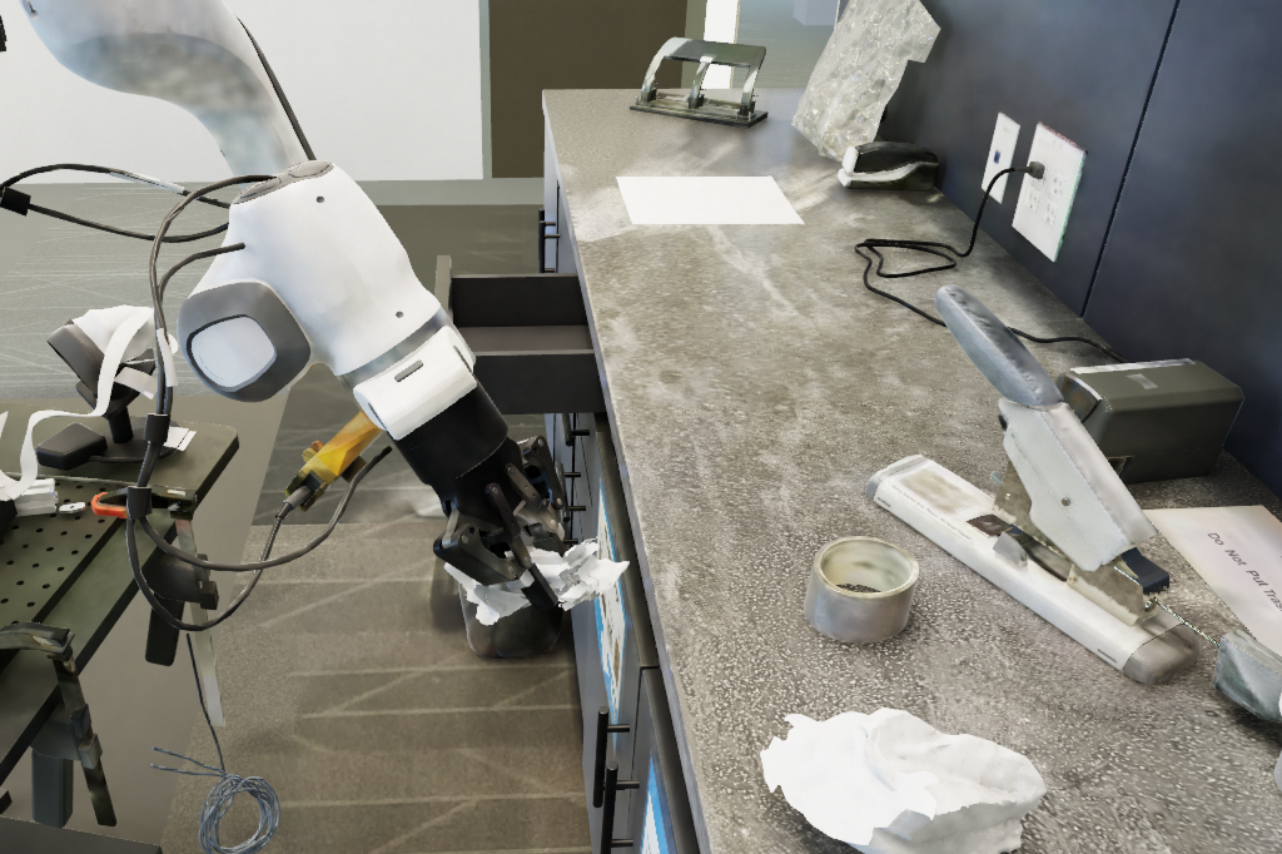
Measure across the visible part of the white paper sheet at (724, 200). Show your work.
Physical span: about 26.4 cm
Opposite edges: (623, 200), (787, 200)
Apparent span = 787 - 623 = 164 px
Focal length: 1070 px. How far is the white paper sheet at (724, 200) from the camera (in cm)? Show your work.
Distance = focal length * physical span / apparent span = 1070 * 26.4 / 164 = 172.2 cm
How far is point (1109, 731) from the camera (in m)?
0.786
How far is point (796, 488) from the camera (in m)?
1.048
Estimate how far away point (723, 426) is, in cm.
114.6
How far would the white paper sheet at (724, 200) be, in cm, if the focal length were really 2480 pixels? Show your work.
Distance = focal length * physical span / apparent span = 2480 * 26.4 / 164 = 399.2 cm
